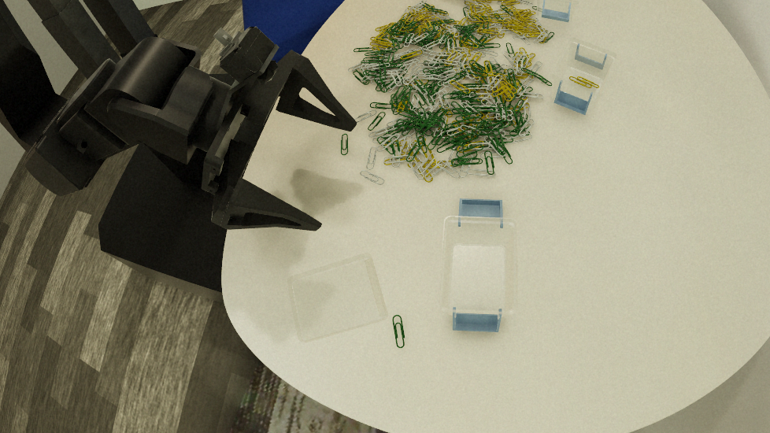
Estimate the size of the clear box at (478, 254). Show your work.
Real size ≈ 11.2 cm
Endpoints: (476, 331), (481, 199)
Size in pixels = √((481 − 476)² + (331 − 199)²) = 132 px
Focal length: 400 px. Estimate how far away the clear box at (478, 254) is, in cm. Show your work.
Depth = focal length × real size ÷ size in pixels = 400 × 11.2 ÷ 132 = 33.9 cm
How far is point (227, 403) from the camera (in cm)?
85.2
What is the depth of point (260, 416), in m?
0.835
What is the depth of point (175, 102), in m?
0.244
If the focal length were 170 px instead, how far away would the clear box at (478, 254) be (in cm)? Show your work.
Depth = focal length × real size ÷ size in pixels = 170 × 11.2 ÷ 132 = 14.4 cm
